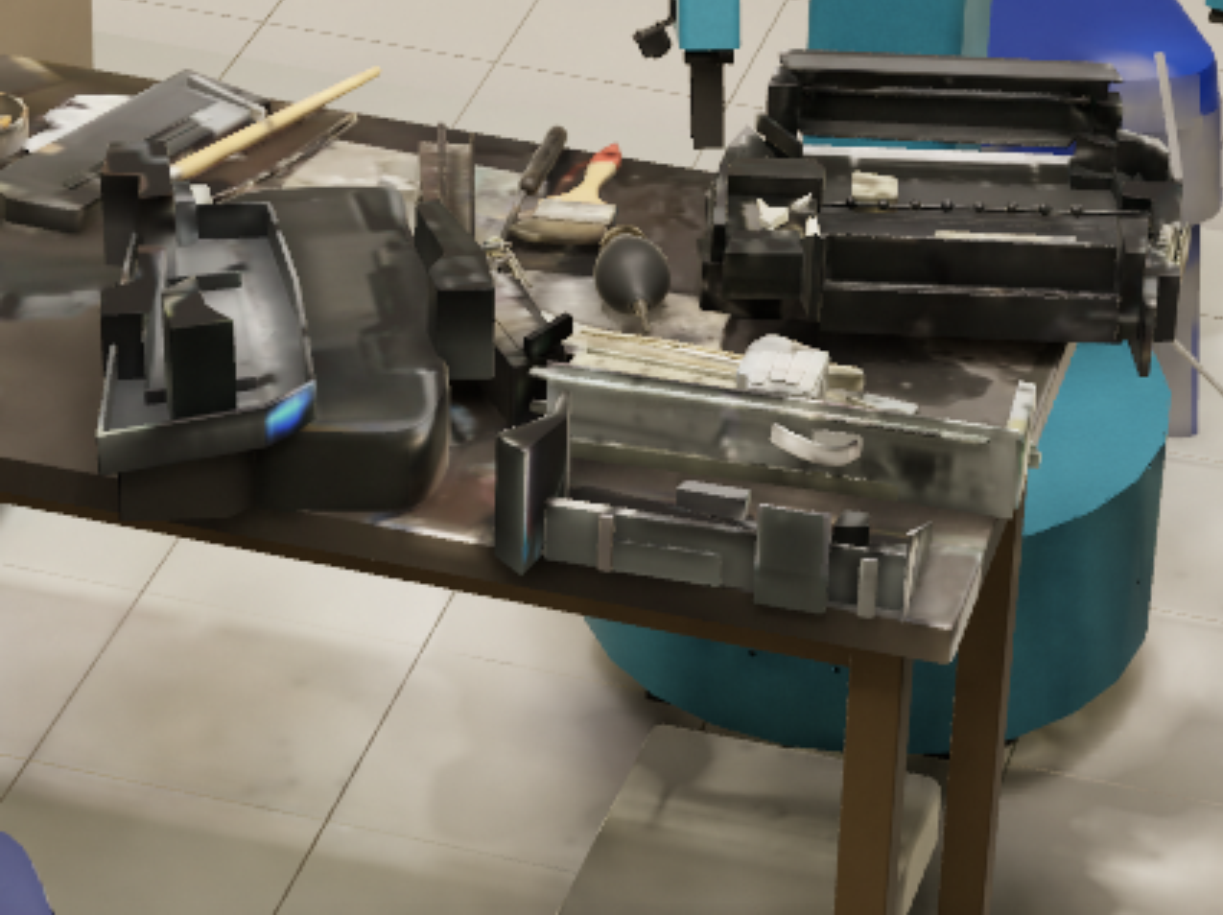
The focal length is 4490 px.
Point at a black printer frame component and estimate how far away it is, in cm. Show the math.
Location: (850, 257)
Endpoints: (719, 163), (1191, 229)
Size in pixels = sqrt((1191 - 719)^2 + (229 - 163)^2) = 477 px
Physical size: about 37.9 cm
Distance from the camera = focal length * physical size / size in pixels = 4490 * 37.9 / 477 = 356.8 cm
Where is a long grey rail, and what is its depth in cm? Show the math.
Location: (835, 444)
Endpoints: (527, 375), (1035, 446)
Size in pixels = sqrt((1035 - 527)^2 + (446 - 375)^2) = 513 px
Physical size: about 37.4 cm
Distance from the camera = focal length * physical size / size in pixels = 4490 * 37.4 / 513 = 327.3 cm
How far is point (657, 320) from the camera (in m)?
3.46
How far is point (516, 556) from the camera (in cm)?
316.1
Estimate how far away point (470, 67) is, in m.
5.36
